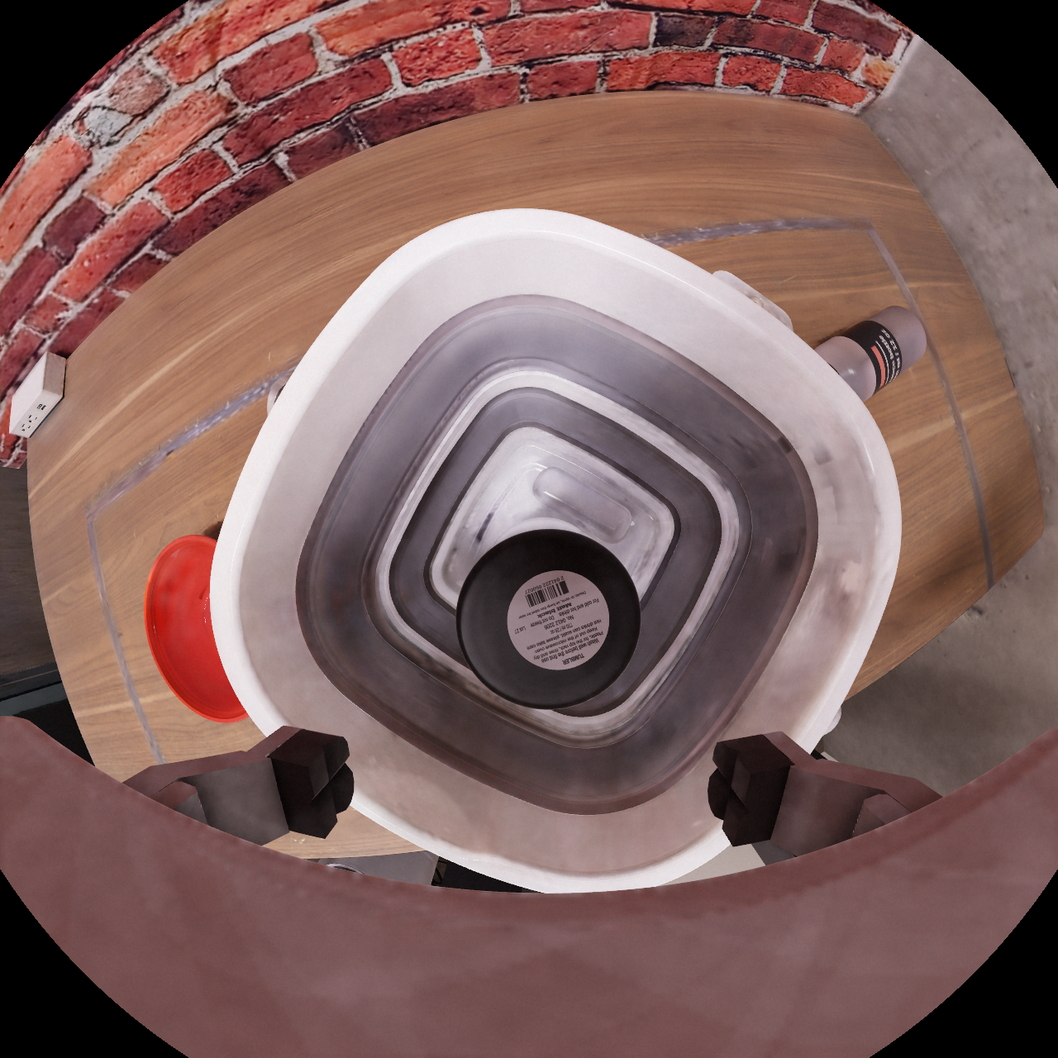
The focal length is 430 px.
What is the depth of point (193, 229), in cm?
32.3
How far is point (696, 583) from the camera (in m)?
0.250
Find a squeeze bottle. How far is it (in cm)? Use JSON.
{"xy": [876, 362], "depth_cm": 26.3}
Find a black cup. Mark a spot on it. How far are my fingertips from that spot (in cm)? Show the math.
Where the fingertips would meet: pixel (529, 776), depth ≈ 8.0 cm
Black cup: pixel (521, 627), depth ≈ 15.7 cm
Forward = object depth - fingertip depth = 15.7 - 8.0 = 7.7 cm
Right of the fingertips ≈ -0.3 cm
Down from the fingertips ≈ -1.5 cm
Distance = √(forward² + right² + down²) = √(7.7² + (-0.3)² + (-1.5)²) = 7.9 cm
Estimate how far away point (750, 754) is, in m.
0.067
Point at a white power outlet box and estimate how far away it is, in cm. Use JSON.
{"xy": [57, 397], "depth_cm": 33.2}
